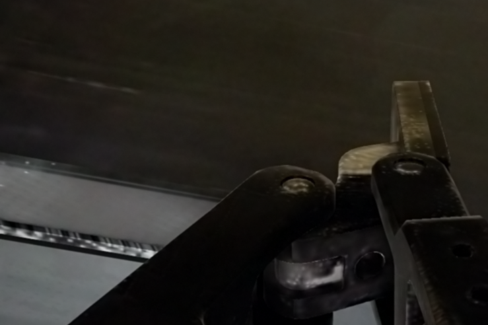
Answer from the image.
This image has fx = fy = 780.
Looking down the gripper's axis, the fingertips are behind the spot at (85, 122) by 3.1 centimetres.
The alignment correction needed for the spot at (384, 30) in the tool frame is 1.7 centimetres to the left and 1.2 centimetres down.
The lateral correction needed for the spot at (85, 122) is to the left.
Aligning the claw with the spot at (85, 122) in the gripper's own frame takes 9.9 centimetres to the left and 1.5 centimetres down.
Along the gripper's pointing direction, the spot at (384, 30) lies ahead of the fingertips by 9.9 centimetres.
